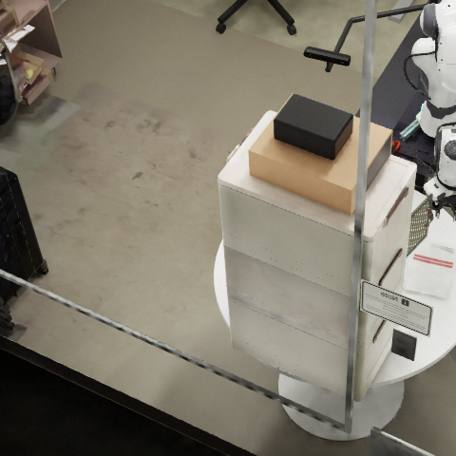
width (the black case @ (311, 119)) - 0.14m
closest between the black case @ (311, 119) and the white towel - the black case
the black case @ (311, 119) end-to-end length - 0.20m
